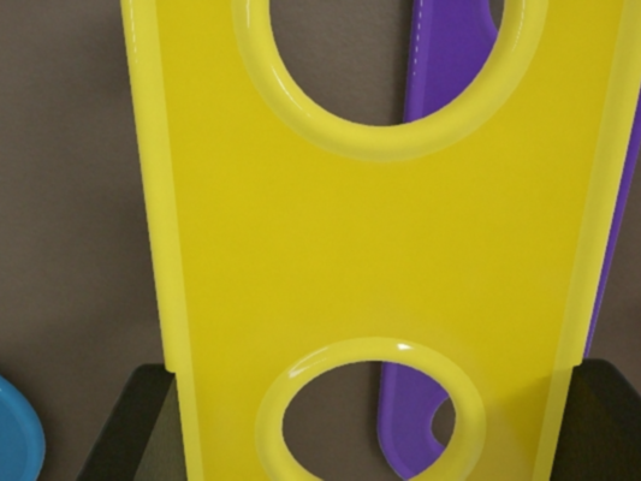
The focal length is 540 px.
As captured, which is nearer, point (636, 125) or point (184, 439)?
point (184, 439)

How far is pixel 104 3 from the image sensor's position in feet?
0.344

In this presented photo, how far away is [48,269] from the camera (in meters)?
0.125

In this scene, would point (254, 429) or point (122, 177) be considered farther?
point (122, 177)

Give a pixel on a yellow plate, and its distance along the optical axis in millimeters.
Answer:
(290, 271), 62 millimeters

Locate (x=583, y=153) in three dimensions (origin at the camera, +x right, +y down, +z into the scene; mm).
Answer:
(28, -9, 57)

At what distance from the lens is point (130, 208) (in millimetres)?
120

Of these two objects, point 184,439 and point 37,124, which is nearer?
point 184,439

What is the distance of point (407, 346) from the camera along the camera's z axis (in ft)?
0.215

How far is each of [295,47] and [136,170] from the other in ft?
0.142

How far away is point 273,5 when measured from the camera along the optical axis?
0.351 ft

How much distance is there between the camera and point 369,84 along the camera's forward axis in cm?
11.4

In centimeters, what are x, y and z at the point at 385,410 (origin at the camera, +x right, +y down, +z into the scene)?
(1.7, 4.4, 13.8)

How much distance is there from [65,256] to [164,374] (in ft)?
0.236

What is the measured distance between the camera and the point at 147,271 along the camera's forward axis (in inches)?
4.97

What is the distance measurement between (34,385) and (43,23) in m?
0.088

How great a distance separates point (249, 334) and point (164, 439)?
1.5cm

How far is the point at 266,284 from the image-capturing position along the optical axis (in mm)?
62
